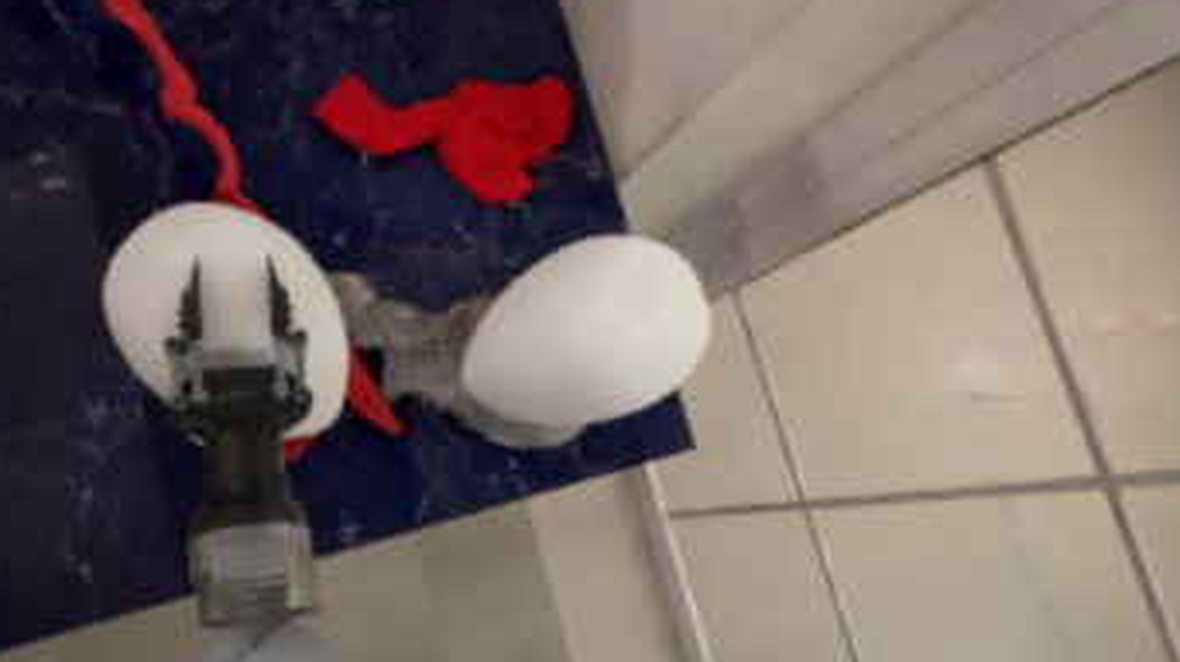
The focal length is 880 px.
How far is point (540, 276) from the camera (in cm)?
76.0
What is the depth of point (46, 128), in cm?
90.4
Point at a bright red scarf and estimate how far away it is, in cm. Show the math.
Position in the image: (519, 125)
Edges: (343, 137), (558, 141)
Size in the image = √((558 − 343)² + (141 − 137)²) = 215 px
Actual size ≈ 25.3 cm
Distance from the camera = focal length × actual size ÷ size in the image = 880 × 25.3 ÷ 215 = 103.6 cm
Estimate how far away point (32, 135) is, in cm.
89.9
